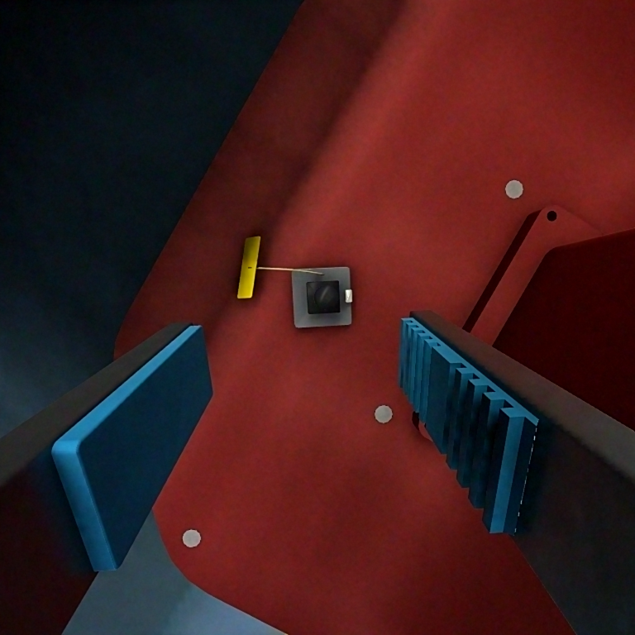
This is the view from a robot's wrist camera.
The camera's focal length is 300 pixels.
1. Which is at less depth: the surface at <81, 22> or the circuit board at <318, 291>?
circuit board at <318, 291>
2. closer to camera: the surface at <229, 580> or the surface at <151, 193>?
surface at <229, 580>
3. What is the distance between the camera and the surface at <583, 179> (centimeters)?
20.2
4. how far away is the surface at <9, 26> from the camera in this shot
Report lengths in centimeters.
48.6
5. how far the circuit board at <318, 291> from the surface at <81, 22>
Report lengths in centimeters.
69.5
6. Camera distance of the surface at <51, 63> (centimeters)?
49.1
